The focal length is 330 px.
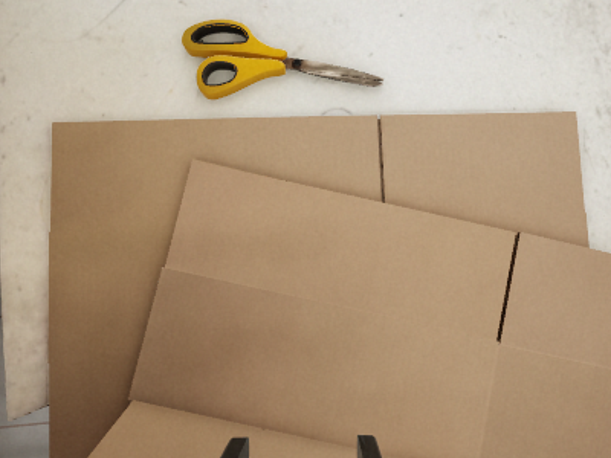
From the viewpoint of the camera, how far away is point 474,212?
0.336 meters

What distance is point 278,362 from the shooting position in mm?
310

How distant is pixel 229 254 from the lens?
0.324 m

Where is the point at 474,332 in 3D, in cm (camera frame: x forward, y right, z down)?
(30.7, 16.7, 10.2)

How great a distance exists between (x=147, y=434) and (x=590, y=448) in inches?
16.51

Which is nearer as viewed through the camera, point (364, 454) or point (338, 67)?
point (364, 454)

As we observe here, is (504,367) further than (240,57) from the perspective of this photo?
No

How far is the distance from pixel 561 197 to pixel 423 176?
15.0 cm

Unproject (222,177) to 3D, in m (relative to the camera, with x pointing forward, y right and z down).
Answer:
(0.334, -0.083, -0.051)

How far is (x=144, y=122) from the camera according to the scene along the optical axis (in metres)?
0.351

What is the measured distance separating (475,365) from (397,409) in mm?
88

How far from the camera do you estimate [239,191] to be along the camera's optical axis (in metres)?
0.332

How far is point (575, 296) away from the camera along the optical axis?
0.311 m

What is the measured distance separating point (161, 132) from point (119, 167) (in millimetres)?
55

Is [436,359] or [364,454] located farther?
[436,359]

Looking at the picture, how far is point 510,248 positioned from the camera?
31.6cm

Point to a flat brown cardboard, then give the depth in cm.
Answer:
(93,347), 32.5 cm

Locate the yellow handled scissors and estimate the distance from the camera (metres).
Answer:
(251, 69), 0.351 metres

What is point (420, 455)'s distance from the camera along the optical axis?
0.965 ft
